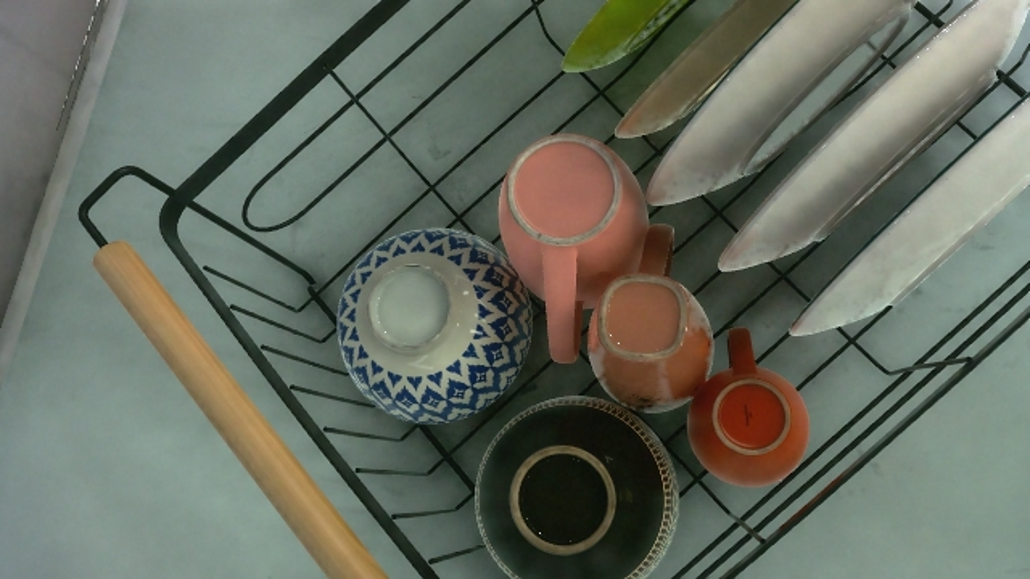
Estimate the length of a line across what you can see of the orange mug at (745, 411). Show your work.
Physical span: about 6.3 cm
Edge pixels: (693, 453), (786, 380)
Span in pixels = sqrt((786 - 693)^2 + (453 - 380)^2) = 118 px
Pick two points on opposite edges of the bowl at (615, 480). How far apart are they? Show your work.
Physical span: about 10.8 cm
Edge pixels: (476, 487), (679, 487)
Span in pixels = 679 - 476 = 203 px
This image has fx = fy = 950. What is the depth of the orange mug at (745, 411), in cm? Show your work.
Distance = focal length * physical span / span in pixels = 950 * 6.3 / 118 = 50.7 cm
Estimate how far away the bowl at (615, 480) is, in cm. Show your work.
Distance = focal length * physical span / span in pixels = 950 * 10.8 / 203 = 50.5 cm
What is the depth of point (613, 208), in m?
0.459
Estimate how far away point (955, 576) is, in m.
0.515
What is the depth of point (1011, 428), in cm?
52.5
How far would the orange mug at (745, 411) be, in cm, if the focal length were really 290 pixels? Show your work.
Distance = focal length * physical span / span in pixels = 290 * 6.3 / 118 = 15.5 cm
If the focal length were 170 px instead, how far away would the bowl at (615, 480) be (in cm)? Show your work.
Distance = focal length * physical span / span in pixels = 170 * 10.8 / 203 = 9.0 cm
